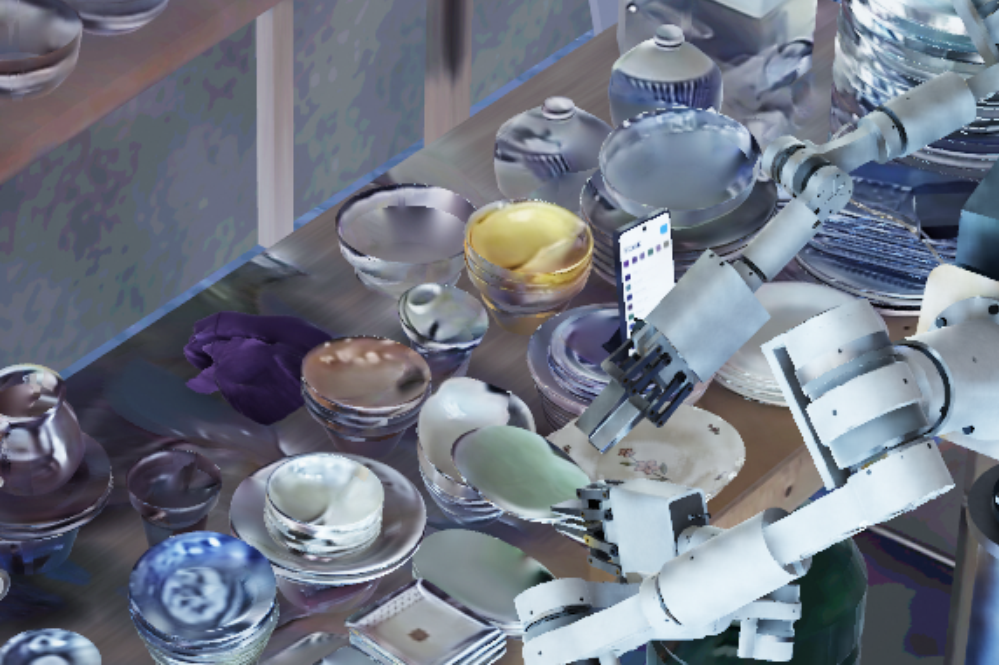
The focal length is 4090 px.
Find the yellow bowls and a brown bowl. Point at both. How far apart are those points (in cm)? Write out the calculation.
Yellow bowls: pixel (526, 250), depth ~ 439.7 cm
Brown bowl: pixel (346, 383), depth ~ 419.0 cm
Gap in the image plane ~ 23.0 cm
Depth gap = 439.7 - 419.0 = 20.7 cm
Total distance = sqrt(gap in the image plane**2 + depth gap**2) = sqrt(23.0**2 + 20.7**2) = 30.9 cm
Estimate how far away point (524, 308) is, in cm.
433.1
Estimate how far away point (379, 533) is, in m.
3.982
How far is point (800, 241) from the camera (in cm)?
396.7
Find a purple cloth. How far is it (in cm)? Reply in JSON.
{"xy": [236, 341], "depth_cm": 426.2}
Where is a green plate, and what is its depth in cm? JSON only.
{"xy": [496, 472], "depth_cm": 394.4}
